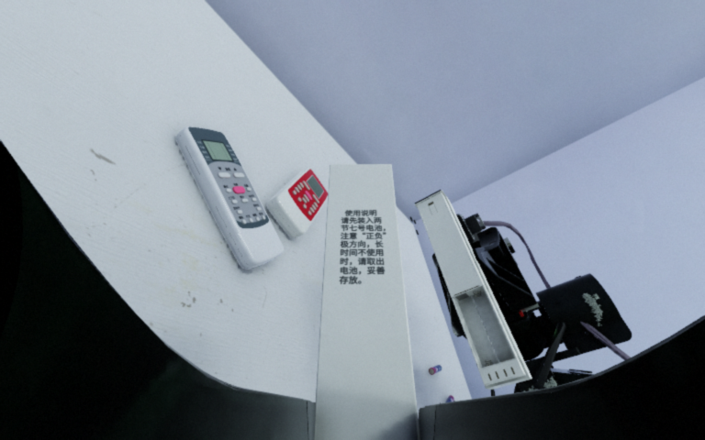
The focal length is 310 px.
> What's the depth to the slim white remote control @ (453,248) in m?
Approx. 0.243 m
> Going by depth from the camera, is the spot at pixel (536,157) the nearer one relative to the spot at pixel (392,271)? (Y/N)
N
> Is the spot at pixel (365,269) farther from the camera than the spot at pixel (667,417)? (Y/N)
Y
> Could you check which is nearer to the camera, the spot at pixel (126,152) or the spot at pixel (670,44)?
The spot at pixel (126,152)
> I'd like the distance from the camera to the spot at pixel (68,173). Use m.
Approx. 0.187 m
